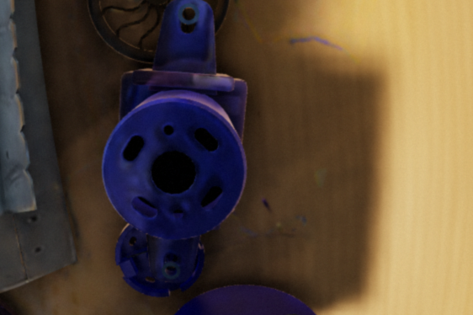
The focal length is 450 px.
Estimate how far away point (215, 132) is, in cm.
8.4
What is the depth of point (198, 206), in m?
0.09
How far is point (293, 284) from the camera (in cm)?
14.7
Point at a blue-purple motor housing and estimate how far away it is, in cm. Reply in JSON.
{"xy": [175, 109], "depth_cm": 8.3}
